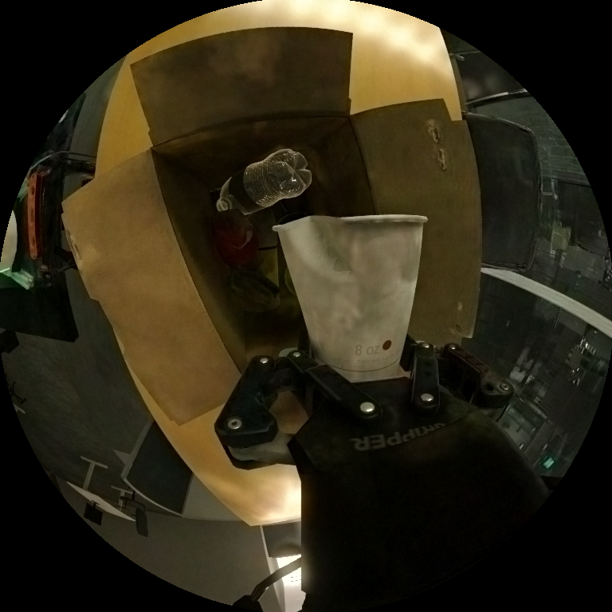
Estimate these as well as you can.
Question: Depth reading at the paper cup located at 366,306?
Answer: 9.7 centimetres

Question: Depth reading at the red rounded toy located at 237,249?
Answer: 25.0 centimetres

Question: Depth reading at pixel 337,272?
Answer: 9.3 centimetres

Question: Depth reading at the water bottle located at 267,179?
Answer: 20.3 centimetres

Question: Depth reading at pixel 111,233?
Answer: 10.5 centimetres

Question: Depth reading at pixel 461,299?
Answer: 15.4 centimetres

